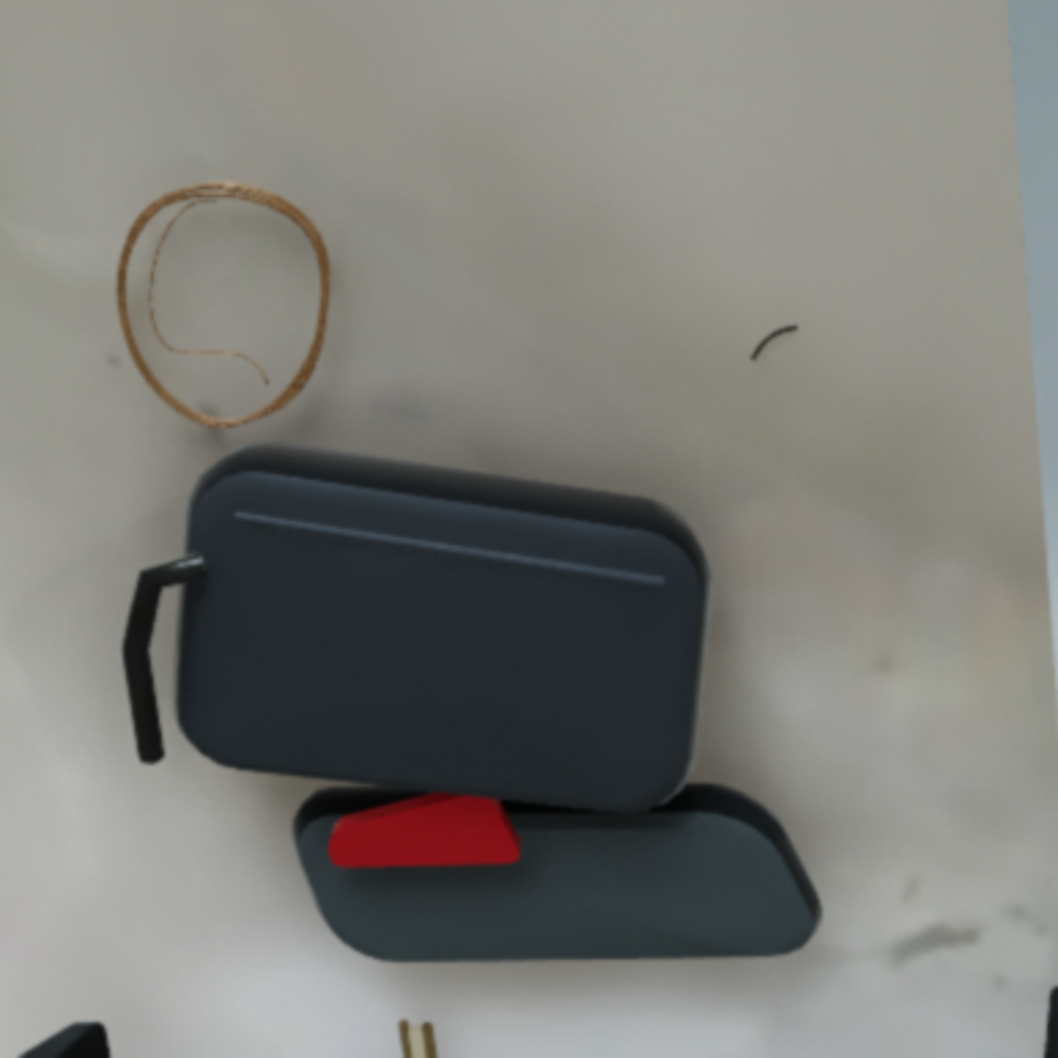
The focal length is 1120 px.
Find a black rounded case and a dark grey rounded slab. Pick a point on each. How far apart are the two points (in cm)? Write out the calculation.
Black rounded case: at (541, 612), depth ≈ 13.4 cm
Dark grey rounded slab: at (549, 881), depth ≈ 14.9 cm
Gap in the image plane ≈ 3.7 cm
Depth gap = 14.9 − 13.4 = 1.5 cm
Total distance = √(gap in the image plane² + depth gap²) = √(3.7² + 1.5²) = 4.0 cm
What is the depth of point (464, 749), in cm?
13.9
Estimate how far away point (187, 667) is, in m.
0.14
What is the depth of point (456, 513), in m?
0.13
